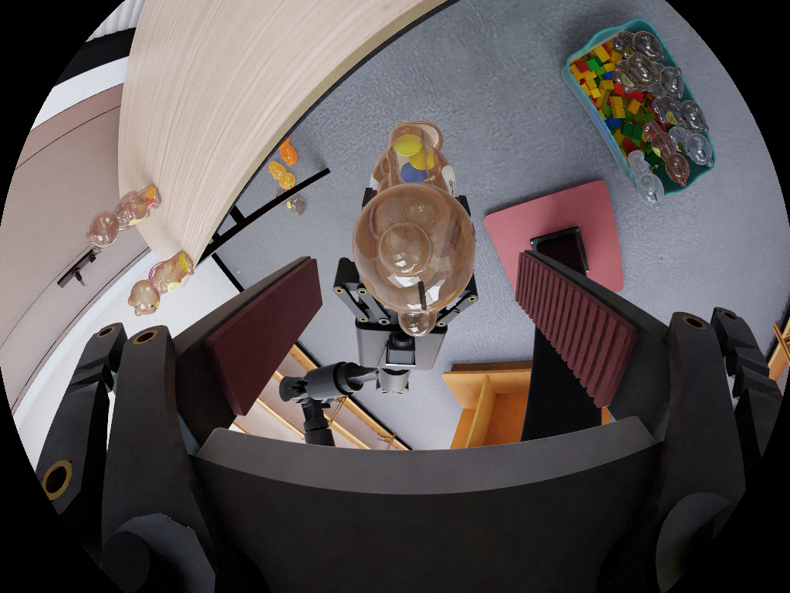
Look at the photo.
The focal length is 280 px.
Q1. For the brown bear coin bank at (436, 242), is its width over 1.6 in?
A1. yes

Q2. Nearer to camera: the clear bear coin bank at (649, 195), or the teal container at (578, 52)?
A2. That's the teal container.

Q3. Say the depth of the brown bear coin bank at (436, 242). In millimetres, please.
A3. The brown bear coin bank at (436, 242) sits about 125 mm away.

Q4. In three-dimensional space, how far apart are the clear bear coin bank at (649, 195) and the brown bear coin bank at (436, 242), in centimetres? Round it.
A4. 67 cm or so.

